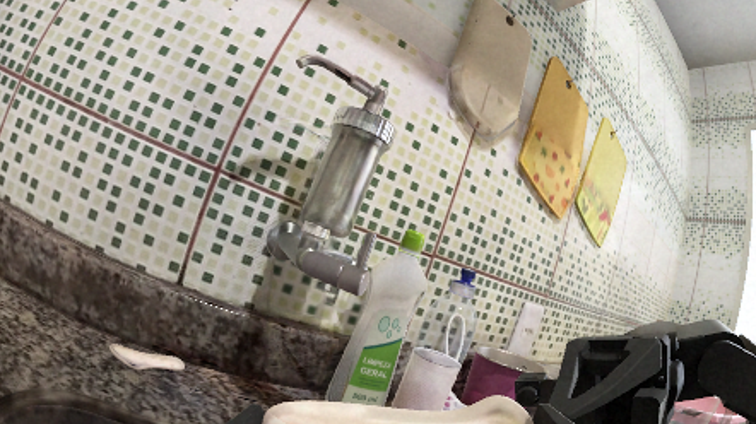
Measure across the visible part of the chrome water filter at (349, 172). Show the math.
Actual size ≈ 5.5 cm
Edge pixels: (321, 160), (370, 182)
Size in pixels = √((370 - 321)² + (182 - 160)²) = 54 px
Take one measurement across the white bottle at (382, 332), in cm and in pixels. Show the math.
Actual size ≈ 5.6 cm
Edge pixels: (357, 323), (403, 340)
Size in pixels = √((403 - 357)² + (340 - 323)²) = 49 px
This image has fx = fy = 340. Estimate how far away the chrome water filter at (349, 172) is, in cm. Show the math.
Depth = focal length · actual size / size in pixels = 340 · 5.5 / 54 = 34.6 cm
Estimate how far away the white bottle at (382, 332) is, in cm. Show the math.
Depth = focal length · actual size / size in pixels = 340 · 5.6 / 49 = 38.9 cm
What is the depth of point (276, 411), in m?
0.088
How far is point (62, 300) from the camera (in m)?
0.227
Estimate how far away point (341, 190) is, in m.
0.318
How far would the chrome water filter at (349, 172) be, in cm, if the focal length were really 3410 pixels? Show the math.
Depth = focal length · actual size / size in pixels = 3410 · 5.5 / 54 = 347.3 cm
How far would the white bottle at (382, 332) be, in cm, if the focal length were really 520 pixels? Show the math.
Depth = focal length · actual size / size in pixels = 520 · 5.6 / 49 = 59.4 cm
